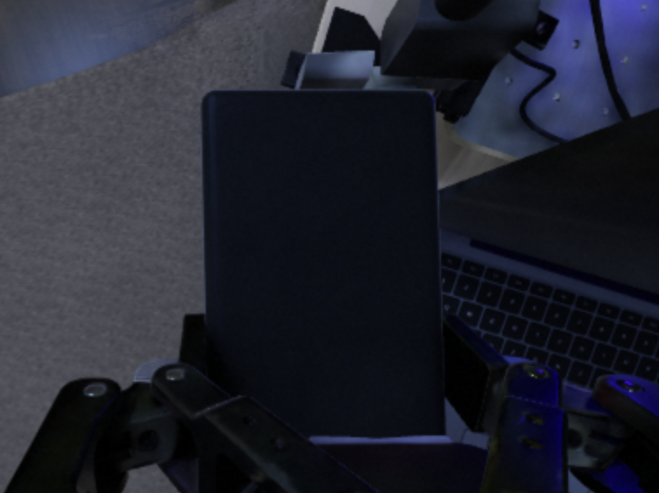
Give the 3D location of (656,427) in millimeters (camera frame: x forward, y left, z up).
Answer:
(116, -66, -40)

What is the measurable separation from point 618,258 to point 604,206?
11.4 centimetres

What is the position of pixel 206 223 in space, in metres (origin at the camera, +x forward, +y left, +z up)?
(0.147, 0.039, 0.006)

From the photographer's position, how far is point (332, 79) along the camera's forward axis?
12.29 inches

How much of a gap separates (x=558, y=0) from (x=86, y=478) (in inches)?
18.64

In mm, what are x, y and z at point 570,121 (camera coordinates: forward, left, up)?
(442, -175, 90)

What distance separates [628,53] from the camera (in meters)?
0.454

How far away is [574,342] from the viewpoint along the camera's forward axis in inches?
16.89

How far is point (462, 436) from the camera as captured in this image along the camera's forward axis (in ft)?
1.331

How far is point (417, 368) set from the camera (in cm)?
15.5

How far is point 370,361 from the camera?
0.151 metres

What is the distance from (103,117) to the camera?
105.8 cm

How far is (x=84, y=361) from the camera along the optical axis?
40.18 inches

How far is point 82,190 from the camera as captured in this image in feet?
3.406
